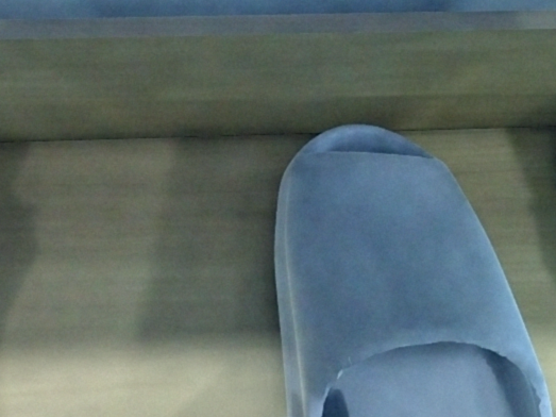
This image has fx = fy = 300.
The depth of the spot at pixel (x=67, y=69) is 0.171 meters.
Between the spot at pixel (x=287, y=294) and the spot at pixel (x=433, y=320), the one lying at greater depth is the spot at pixel (x=287, y=294).
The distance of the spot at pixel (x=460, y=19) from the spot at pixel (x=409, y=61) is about 0.029 meters.
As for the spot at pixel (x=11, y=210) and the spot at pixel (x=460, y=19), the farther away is the spot at pixel (x=11, y=210).
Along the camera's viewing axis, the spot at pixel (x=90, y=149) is 0.224 meters out.
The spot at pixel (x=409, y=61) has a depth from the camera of 0.152 meters.
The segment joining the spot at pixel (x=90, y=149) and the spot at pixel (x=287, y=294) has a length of 0.180 meters.
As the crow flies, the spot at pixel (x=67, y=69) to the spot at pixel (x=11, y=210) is 0.101 meters.
